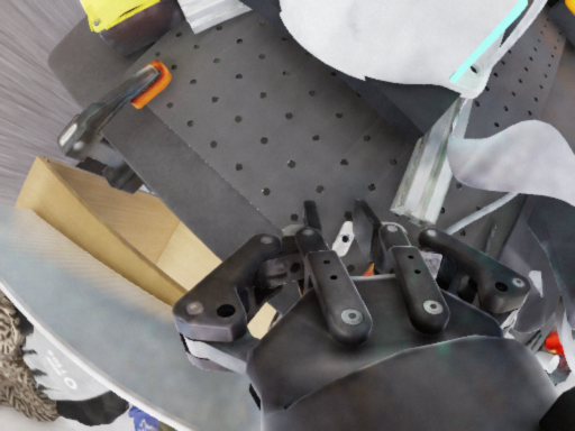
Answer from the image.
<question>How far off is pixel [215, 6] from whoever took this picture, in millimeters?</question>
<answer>Around 179 mm.</answer>
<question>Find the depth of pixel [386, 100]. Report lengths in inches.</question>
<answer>Roughly 6.1 in.</answer>
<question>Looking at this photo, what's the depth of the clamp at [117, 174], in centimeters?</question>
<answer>I'd say 24.5 cm.</answer>
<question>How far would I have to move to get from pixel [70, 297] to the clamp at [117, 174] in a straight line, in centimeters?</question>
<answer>Straight line: 13.2 cm.</answer>
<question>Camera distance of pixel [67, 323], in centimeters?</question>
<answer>Maybe 12.8 cm.</answer>
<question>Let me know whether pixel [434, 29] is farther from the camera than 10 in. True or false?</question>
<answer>False</answer>
